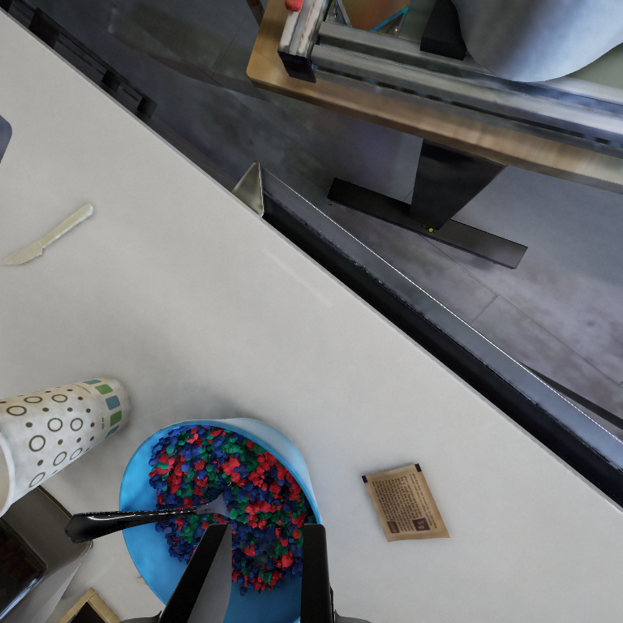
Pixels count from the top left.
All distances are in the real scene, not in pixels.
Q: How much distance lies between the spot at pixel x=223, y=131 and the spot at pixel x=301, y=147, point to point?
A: 0.340 m
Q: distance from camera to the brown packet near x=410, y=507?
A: 0.242 m
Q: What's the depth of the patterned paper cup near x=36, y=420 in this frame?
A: 0.225 m
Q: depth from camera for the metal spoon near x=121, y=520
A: 0.238 m
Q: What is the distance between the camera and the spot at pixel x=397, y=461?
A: 0.249 m
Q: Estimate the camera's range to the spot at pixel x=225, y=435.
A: 0.244 m
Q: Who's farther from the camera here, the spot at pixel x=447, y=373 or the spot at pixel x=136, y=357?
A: The spot at pixel x=136, y=357
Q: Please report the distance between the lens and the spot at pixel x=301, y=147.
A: 1.102 m
